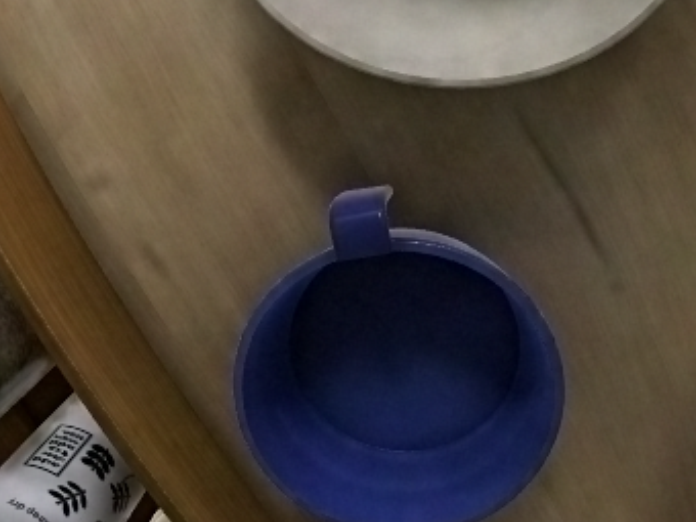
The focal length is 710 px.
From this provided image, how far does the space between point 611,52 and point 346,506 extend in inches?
7.41

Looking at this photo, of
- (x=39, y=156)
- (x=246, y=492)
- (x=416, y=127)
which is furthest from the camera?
(x=246, y=492)

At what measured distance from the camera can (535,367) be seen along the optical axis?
24.3 centimetres

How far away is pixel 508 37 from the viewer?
0.202 metres

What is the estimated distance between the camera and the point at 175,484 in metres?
0.248

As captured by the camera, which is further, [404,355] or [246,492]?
[246,492]

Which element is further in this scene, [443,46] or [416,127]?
[416,127]

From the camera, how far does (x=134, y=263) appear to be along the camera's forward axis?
0.275 m

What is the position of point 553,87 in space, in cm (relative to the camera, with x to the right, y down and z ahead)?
(7.0, -6.3, 23.8)

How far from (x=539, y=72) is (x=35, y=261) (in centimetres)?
17.7

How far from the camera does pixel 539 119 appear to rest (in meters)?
0.242

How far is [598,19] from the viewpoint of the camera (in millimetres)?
189

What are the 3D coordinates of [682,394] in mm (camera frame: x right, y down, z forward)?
(135, 51, 260)

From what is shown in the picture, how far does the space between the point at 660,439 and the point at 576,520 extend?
0.053 meters

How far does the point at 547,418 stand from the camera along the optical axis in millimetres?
224

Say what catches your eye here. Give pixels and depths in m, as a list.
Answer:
- white shaker can (62,520): 0.200 m
- blue container (455,404): 0.270 m

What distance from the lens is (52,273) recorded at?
0.244 m

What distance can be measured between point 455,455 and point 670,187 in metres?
0.132
